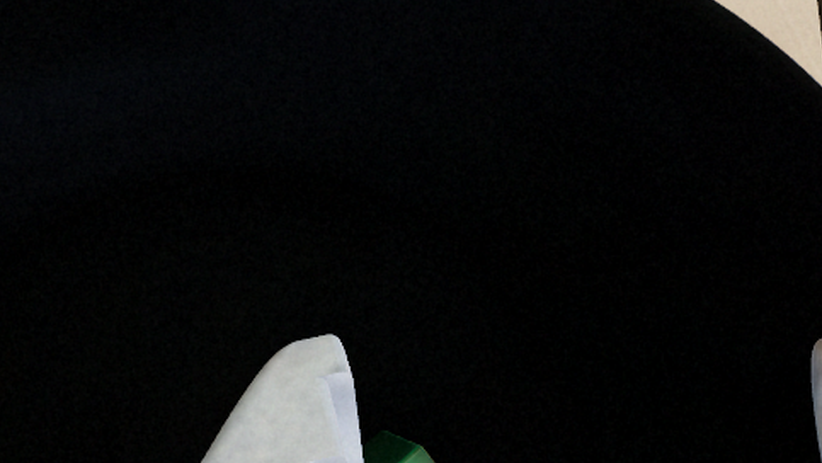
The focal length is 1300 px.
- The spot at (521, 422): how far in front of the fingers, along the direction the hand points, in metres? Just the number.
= 0.051
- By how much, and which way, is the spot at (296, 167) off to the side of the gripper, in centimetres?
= left: 4.3
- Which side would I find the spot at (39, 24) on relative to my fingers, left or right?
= left
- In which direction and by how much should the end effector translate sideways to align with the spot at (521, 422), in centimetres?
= left: 1.2
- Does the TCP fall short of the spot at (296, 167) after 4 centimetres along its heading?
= yes
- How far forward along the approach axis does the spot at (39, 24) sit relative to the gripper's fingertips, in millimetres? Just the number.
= 10
